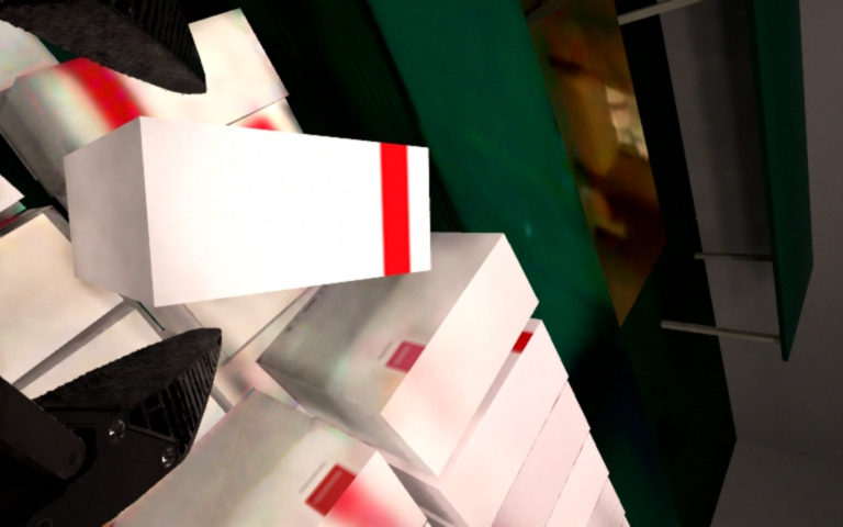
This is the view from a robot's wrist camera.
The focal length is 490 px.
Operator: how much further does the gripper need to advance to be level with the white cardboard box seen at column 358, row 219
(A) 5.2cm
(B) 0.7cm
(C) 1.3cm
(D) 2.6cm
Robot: D
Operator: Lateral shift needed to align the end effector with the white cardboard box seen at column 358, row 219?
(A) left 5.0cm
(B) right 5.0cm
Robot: B
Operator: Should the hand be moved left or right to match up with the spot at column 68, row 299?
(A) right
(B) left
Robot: B
